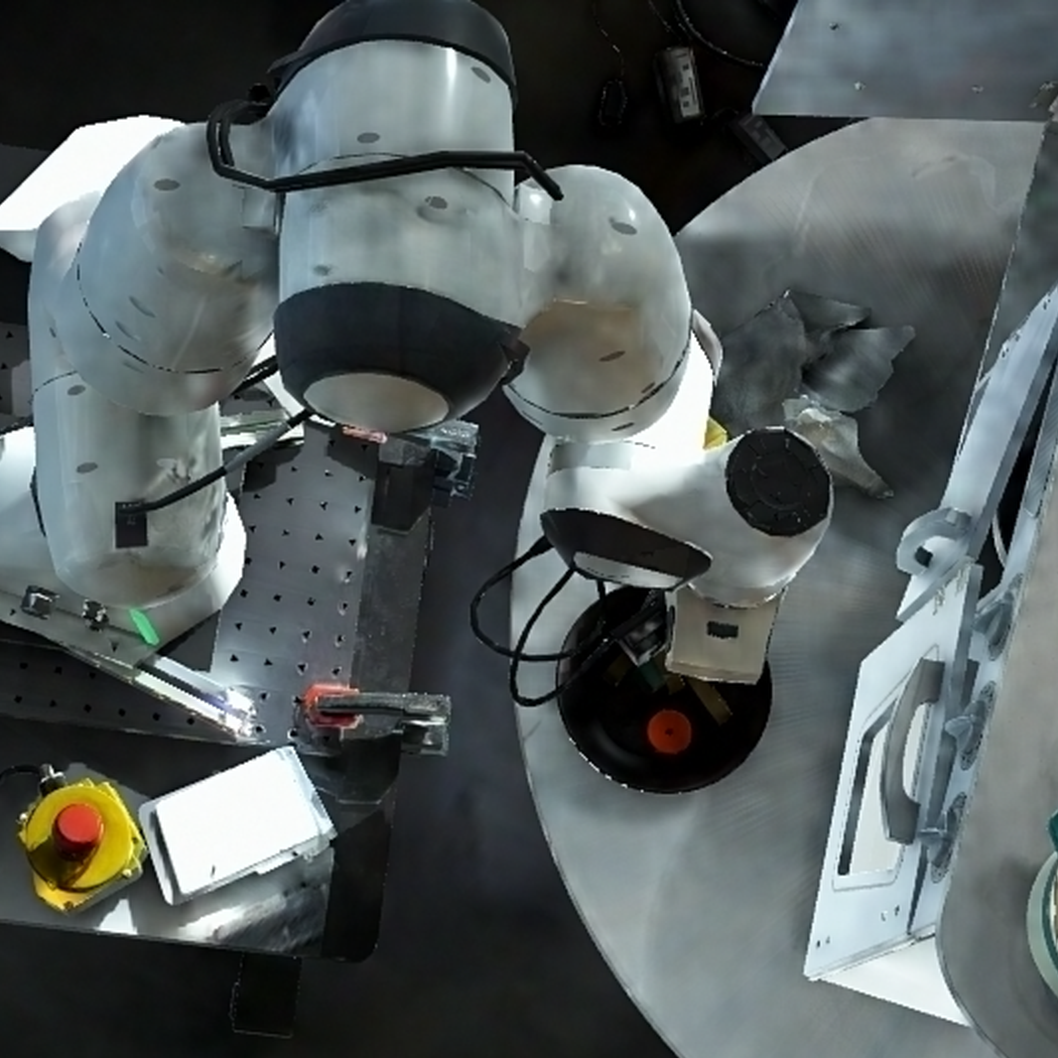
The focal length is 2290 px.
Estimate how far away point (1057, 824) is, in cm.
130.6
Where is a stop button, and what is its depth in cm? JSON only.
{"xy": [76, 840], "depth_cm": 156.3}
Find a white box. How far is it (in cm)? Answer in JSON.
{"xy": [185, 822], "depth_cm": 166.2}
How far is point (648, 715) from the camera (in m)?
1.839
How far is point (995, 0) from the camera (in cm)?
172.8
